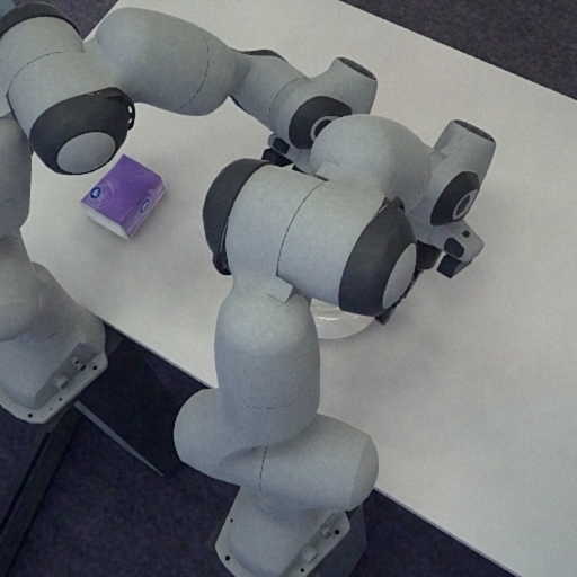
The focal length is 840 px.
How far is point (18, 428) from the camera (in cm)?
222.3
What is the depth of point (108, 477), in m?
2.15
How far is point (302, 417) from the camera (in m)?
0.89
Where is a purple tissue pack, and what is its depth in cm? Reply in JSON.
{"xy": [124, 193], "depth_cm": 149.6}
